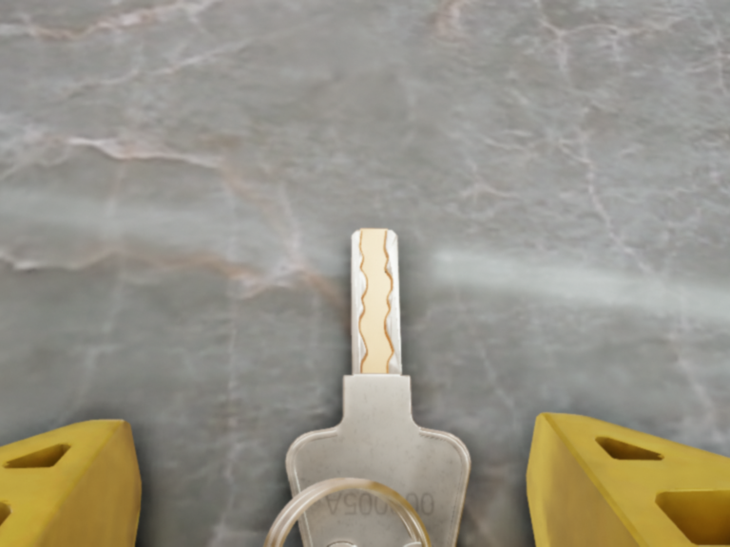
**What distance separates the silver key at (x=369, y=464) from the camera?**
0.102 metres.

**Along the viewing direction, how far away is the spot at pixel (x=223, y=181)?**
0.122 metres.

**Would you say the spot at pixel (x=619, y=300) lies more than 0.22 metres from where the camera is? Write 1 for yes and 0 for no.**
0

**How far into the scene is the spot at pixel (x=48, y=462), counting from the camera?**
0.085 metres.

